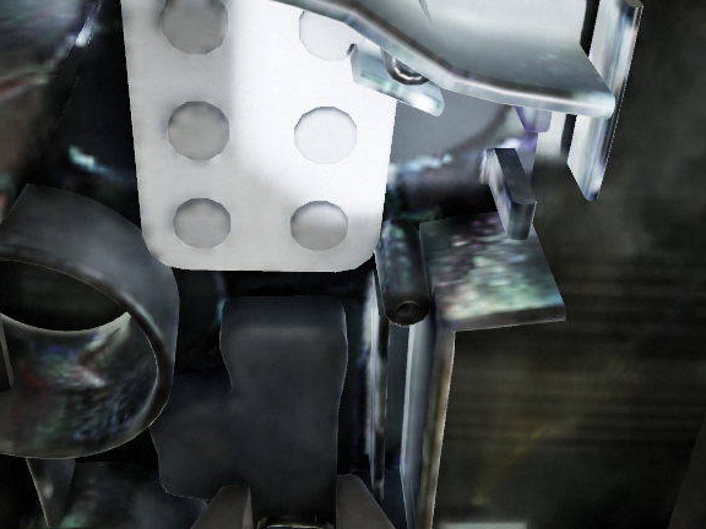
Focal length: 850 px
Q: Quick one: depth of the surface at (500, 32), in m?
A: 0.07 metres
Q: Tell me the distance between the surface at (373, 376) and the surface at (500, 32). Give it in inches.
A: 2 inches
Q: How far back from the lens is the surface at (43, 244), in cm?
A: 8 centimetres
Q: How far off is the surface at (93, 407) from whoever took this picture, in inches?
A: 4 inches
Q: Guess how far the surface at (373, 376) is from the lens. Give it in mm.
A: 98 millimetres
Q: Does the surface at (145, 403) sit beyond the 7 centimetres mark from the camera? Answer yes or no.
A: Yes
